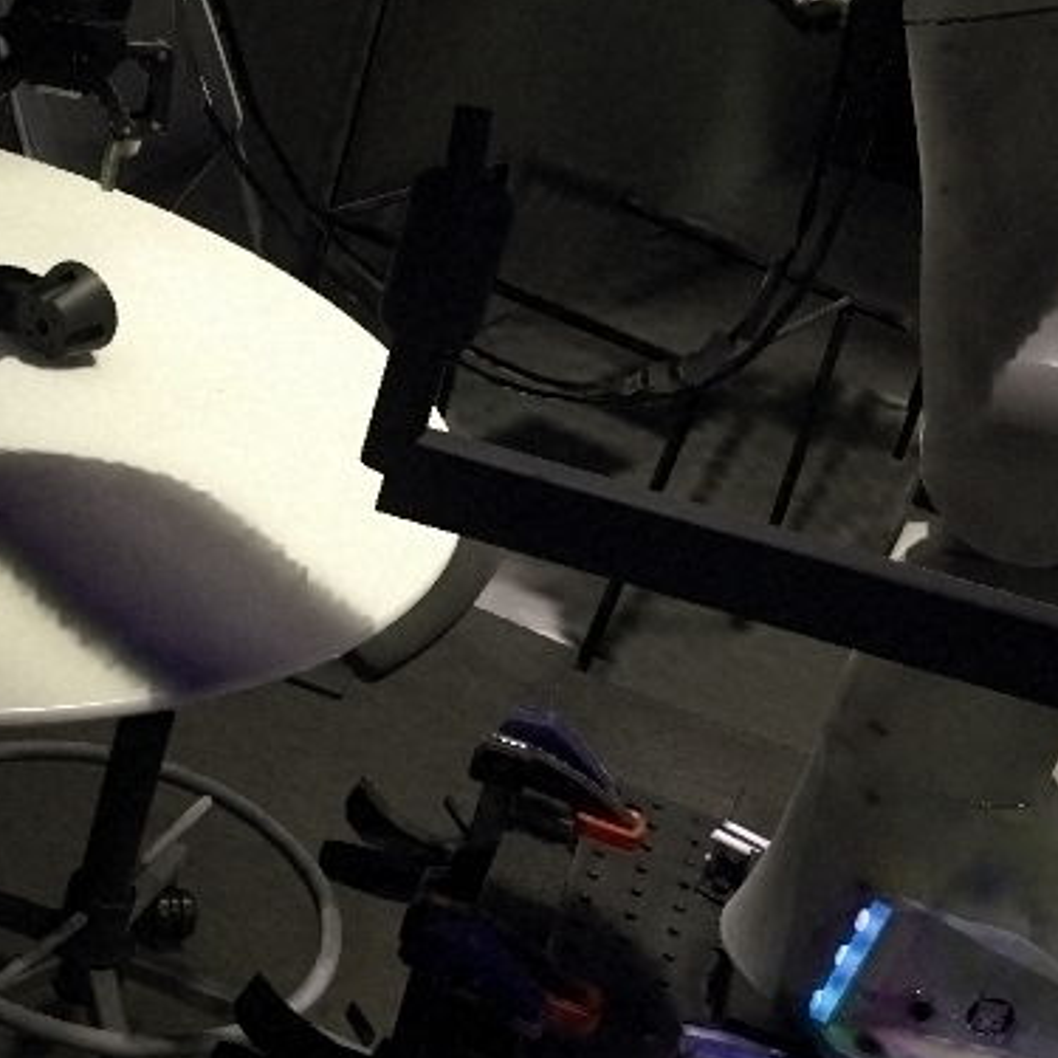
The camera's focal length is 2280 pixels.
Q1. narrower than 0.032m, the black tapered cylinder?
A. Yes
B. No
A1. B. No

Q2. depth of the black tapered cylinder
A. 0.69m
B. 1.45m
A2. B. 1.45m

